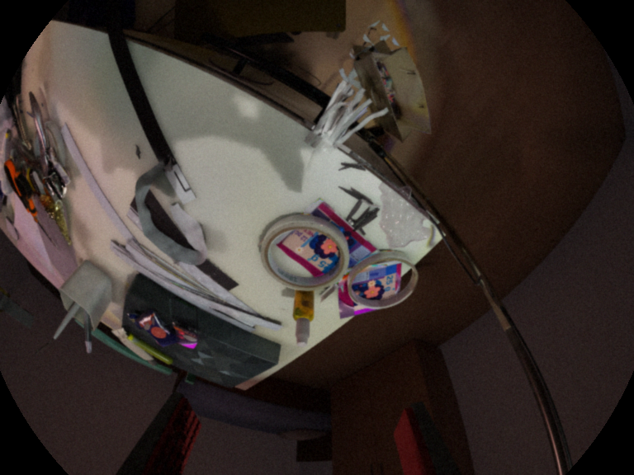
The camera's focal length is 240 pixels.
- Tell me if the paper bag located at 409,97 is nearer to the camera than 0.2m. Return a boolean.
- False
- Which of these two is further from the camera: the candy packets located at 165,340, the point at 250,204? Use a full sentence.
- Seen from the camera, of the candy packets located at 165,340 and the point at 250,204 the further one is the candy packets located at 165,340.
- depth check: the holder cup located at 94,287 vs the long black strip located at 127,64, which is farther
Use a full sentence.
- Seen from the camera, of the holder cup located at 94,287 and the long black strip located at 127,64 the further one is the holder cup.
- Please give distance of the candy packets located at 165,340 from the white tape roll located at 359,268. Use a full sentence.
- Taking depth into account, the candy packets located at 165,340 and the white tape roll located at 359,268 are 0.300m apart.
